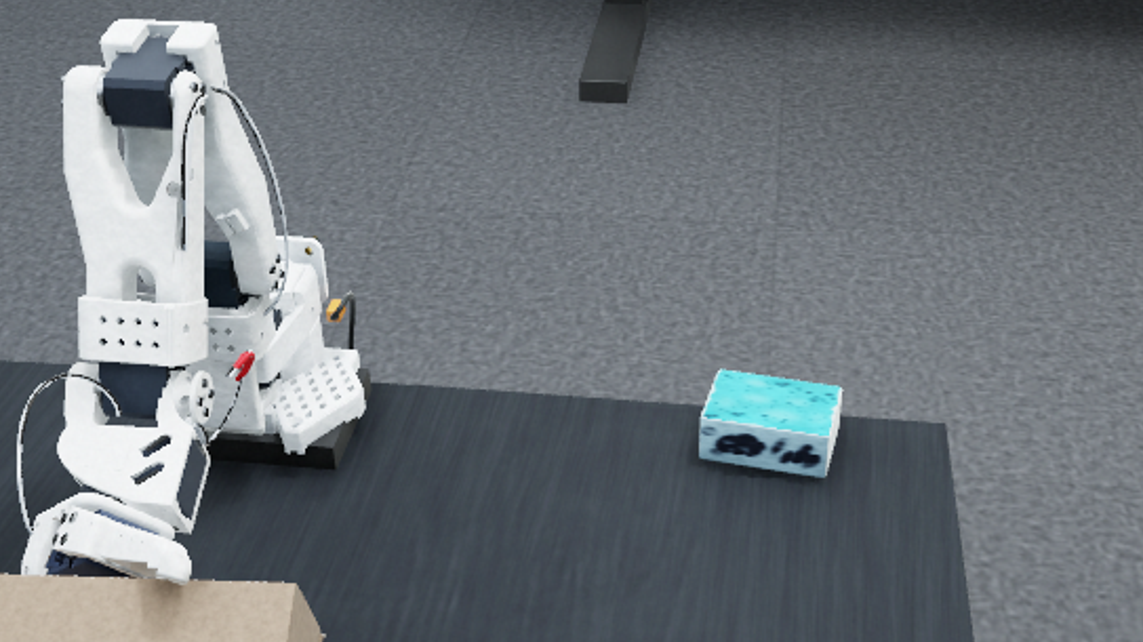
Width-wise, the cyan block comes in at 75 mm.
